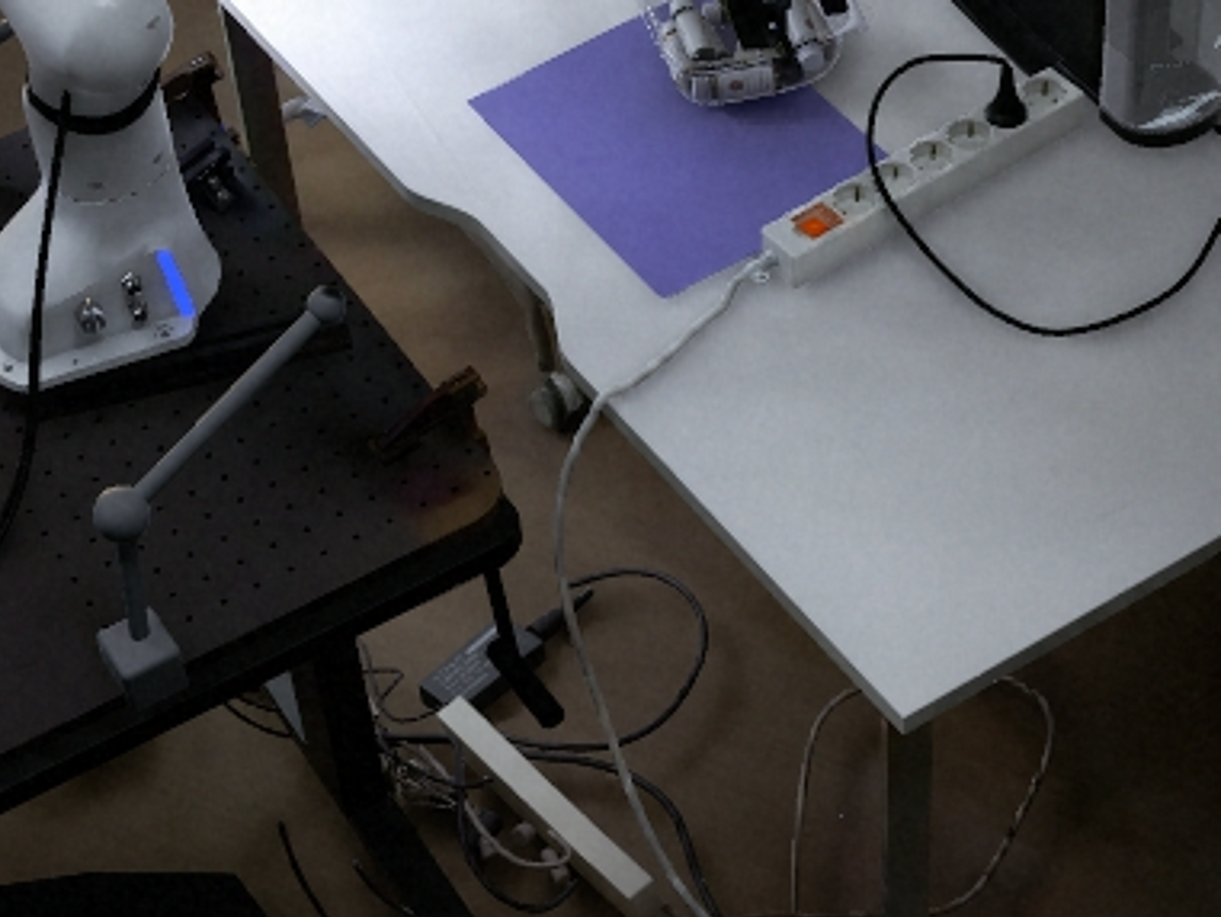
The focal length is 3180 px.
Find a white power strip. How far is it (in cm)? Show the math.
Location: (927, 187)
Endpoints: (968, 112), (1002, 172)
Apparent span = sqrt((1002 - 968)**2 + (172 - 112)**2) = 69 px
True span ~ 6.0 cm
Distance from the camera = focal length * true span / apparent span = 3180 * 6.0 / 69 = 276.5 cm
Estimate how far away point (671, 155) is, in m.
2.842
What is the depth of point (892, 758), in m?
2.511
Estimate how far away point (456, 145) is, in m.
2.886
